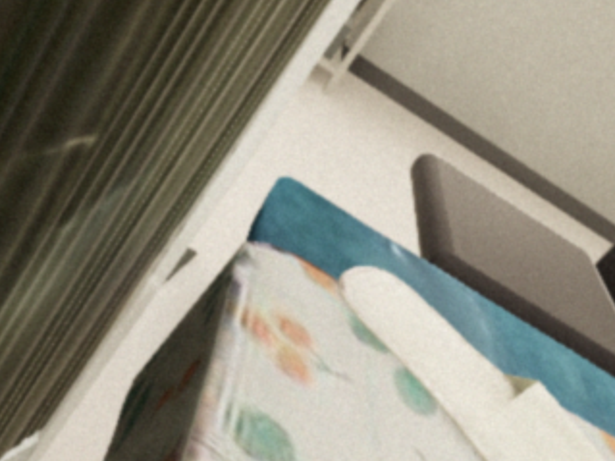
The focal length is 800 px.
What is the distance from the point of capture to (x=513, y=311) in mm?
1271

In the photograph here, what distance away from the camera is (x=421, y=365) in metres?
0.479

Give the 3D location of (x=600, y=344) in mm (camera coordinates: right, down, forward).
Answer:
(492, 190, 1326)

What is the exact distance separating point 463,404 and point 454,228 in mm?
896

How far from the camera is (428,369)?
48.0 cm

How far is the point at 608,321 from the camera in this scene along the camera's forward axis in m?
1.437

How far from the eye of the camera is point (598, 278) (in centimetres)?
160.0

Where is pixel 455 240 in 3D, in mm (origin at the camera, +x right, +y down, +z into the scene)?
(246, 16, 1313)

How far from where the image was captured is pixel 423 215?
140.4 centimetres

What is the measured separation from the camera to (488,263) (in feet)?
4.323

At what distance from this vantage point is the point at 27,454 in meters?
1.106

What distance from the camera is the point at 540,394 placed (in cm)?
49.8

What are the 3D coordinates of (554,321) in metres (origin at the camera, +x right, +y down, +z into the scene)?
(0.404, 0.148, 1.294)

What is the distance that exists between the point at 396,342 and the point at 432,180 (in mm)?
1041
